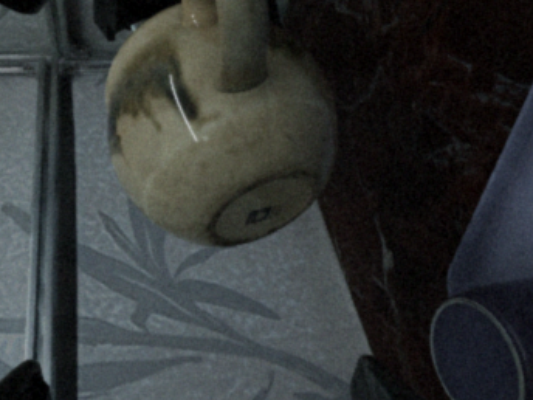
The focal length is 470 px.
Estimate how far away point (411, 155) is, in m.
0.457
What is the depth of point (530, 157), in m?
0.325
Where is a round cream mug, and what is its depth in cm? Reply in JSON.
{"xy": [242, 113], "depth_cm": 16.8}
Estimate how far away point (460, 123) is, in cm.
39.1
